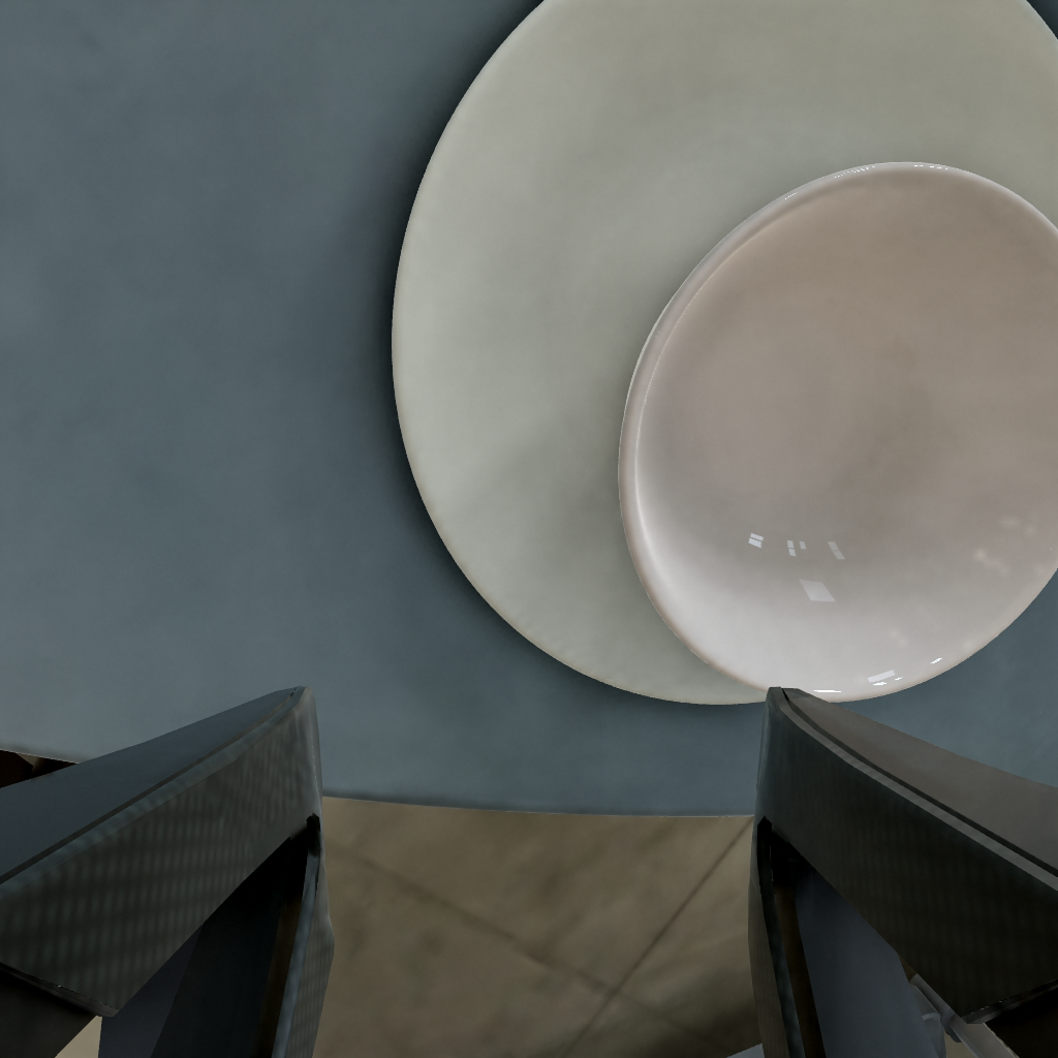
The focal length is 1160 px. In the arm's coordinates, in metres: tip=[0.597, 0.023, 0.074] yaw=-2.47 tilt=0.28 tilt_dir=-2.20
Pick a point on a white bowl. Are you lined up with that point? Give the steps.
White bowl: pixel (910, 311)
Going straight down, the gripper lands at: (324, 394)
Error right in the picture ≈ 0.133 m
Error up in the picture ≈ 0.016 m
Picture right, in the arm's axes = (cos(yaw), sin(yaw)) = (cos(-2.47), sin(-2.47)) = (-0.783, -0.622)
Picture up, in the arm's axes = (-sin(yaw), cos(yaw)) = (0.622, -0.783)
Move = error right * picture right + error up * picture up = 0.133 * (-0.783, -0.622) + 0.016 * (0.622, -0.783) = (-0.094, -0.095) m
New position = tip + move = (0.597, 0.023) + (-0.094, -0.095) = (0.503, -0.072) m
Length of the move = sqrt((-0.094)^2 + (-0.095)^2) = 0.134 m
Lined up (within 0.02 m)? 0.134 >= 0.02, so no
